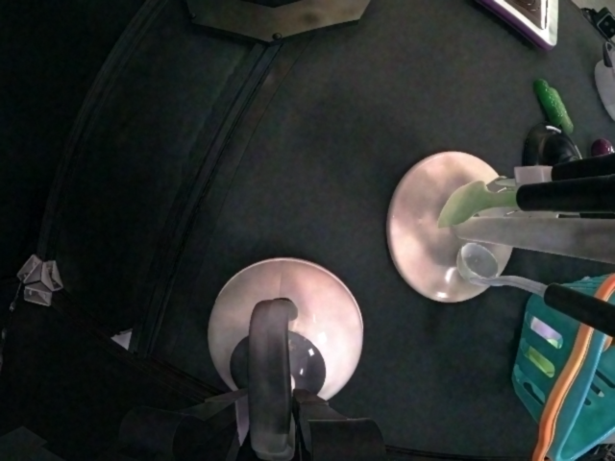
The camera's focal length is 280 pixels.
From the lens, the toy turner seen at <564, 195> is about 0.078 m away.
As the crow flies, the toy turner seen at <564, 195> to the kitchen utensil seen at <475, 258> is 0.145 m.
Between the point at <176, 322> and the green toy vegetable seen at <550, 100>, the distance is 0.466 m.
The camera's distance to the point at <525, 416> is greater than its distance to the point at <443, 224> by 0.054 m.
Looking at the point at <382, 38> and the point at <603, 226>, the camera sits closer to the point at <603, 226>.
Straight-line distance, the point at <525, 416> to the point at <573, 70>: 0.483 m.
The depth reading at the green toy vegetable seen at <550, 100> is 0.212 m.
